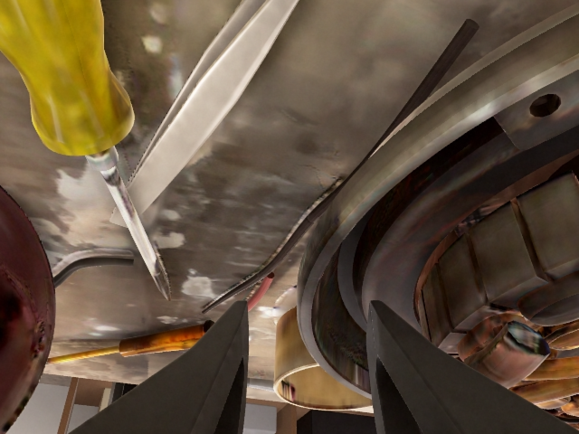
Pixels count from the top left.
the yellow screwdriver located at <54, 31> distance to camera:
0.101 meters
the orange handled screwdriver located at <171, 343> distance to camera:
0.246 meters
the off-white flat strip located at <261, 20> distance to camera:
0.106 meters
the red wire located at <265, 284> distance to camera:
0.213 meters
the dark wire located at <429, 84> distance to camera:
0.134 meters
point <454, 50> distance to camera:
0.126 meters
